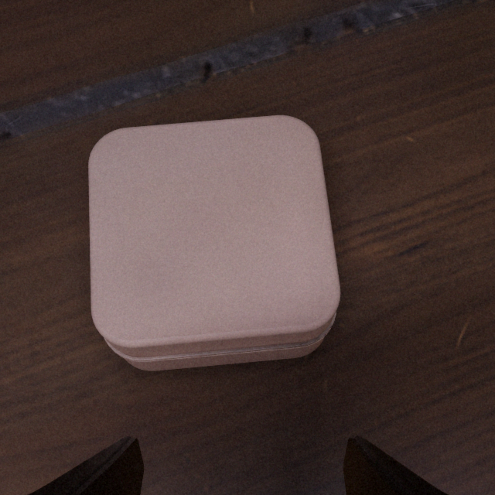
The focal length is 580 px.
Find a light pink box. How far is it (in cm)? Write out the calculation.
Location: (216, 193)
Edges: (200, 121), (221, 364)
Size in pixels = √((221 - 200)² + (364 - 121)²) = 244 px
Physical size ≈ 10.3 cm
Depth = focal length × physical size / size in pixels = 580 × 10.3 / 244 = 24.5 cm
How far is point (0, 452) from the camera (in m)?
0.256
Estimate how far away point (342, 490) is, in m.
0.252
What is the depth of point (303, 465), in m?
0.254
